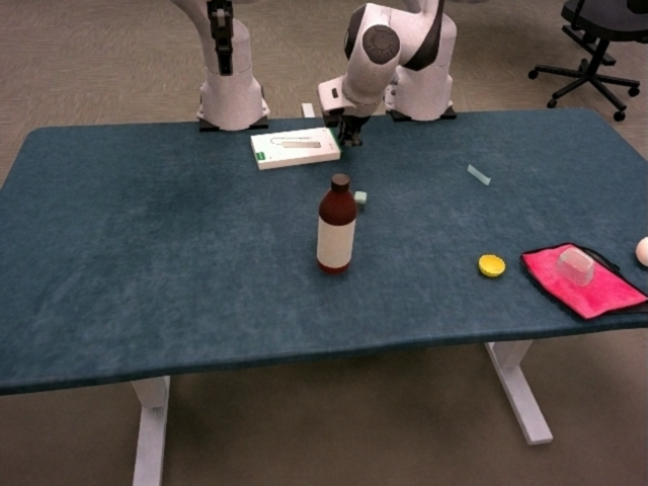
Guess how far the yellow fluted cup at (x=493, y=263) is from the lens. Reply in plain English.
Roughly 942 millimetres from the viewpoint.
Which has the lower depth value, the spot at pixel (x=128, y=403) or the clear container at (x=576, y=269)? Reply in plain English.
The clear container at (x=576, y=269), by the look of it.
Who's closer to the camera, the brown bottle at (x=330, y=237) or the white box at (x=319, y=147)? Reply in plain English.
I'd say the brown bottle.
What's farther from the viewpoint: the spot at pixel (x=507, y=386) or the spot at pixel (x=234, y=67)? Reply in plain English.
The farther one is the spot at pixel (x=507, y=386).
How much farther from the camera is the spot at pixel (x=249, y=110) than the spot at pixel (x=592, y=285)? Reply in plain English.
Around 342 millimetres, I think.
